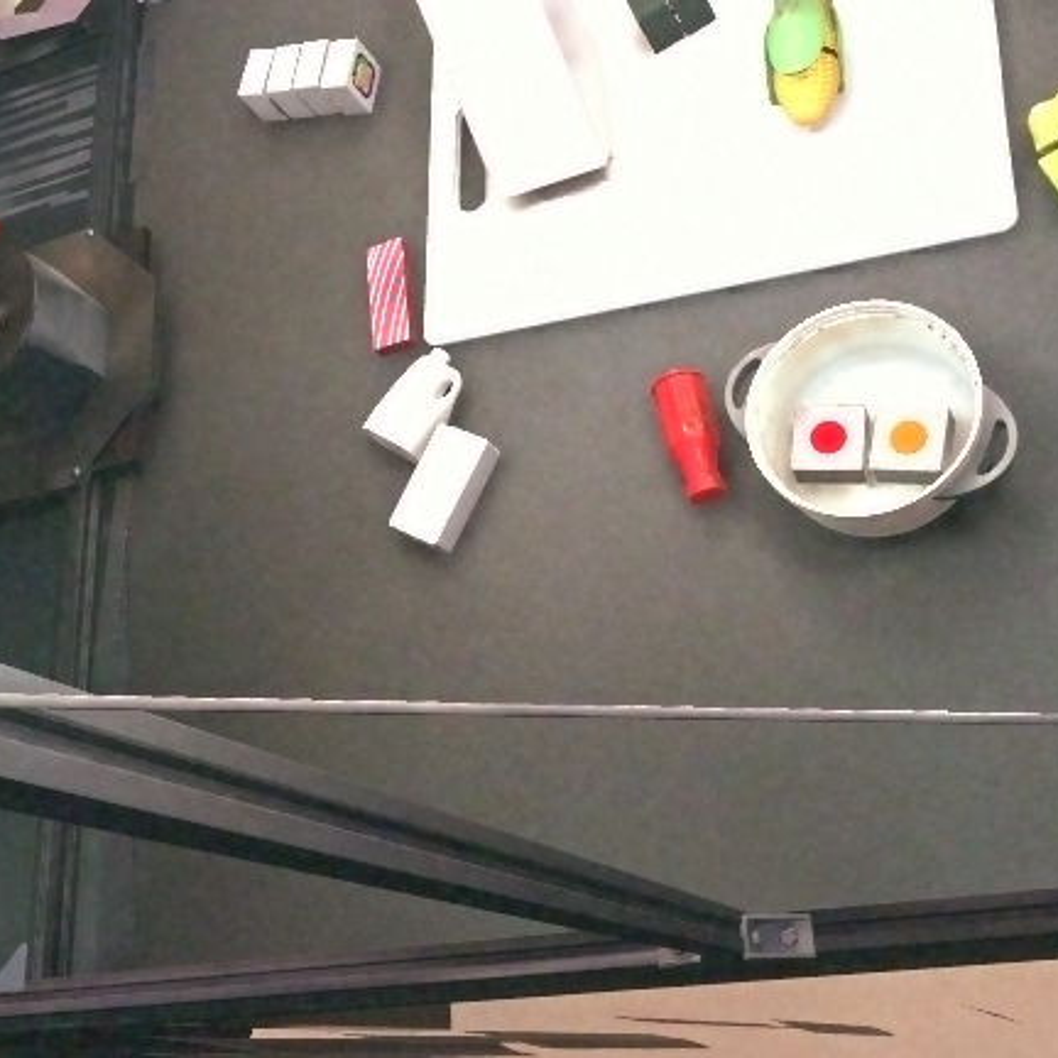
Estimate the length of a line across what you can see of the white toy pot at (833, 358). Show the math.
Actual size ≈ 11.6 cm
Edges: (766, 479), (974, 359)
Size in the image = √((974 - 766)² + (479 - 359)²) = 240 px
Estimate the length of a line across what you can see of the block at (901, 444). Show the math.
Actual size ≈ 4.0 cm
Edges: (871, 444), (952, 444)
Size in the image = 952 - 871 = 81 px
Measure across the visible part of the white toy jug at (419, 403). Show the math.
Actual size ≈ 6.8 cm
Edges: (388, 447), (450, 360)
Size in the image = √((450 - 388)² + (447 - 360)²) = 107 px
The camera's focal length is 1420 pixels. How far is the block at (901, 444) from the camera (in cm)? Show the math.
Distance = focal length · actual size / size in the image = 1420 · 4.0 / 81 = 70.1 cm
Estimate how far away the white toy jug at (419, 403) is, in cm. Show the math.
Distance = focal length · actual size / size in the image = 1420 · 6.8 / 107 = 90.2 cm
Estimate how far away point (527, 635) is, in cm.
81.1
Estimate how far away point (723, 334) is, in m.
0.82
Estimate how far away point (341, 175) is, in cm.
98.4
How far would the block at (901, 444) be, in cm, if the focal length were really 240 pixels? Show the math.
Distance = focal length · actual size / size in the image = 240 · 4.0 / 81 = 11.9 cm
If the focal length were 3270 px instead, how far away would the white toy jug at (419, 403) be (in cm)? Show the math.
Distance = focal length · actual size / size in the image = 3270 · 6.8 / 107 = 207.8 cm
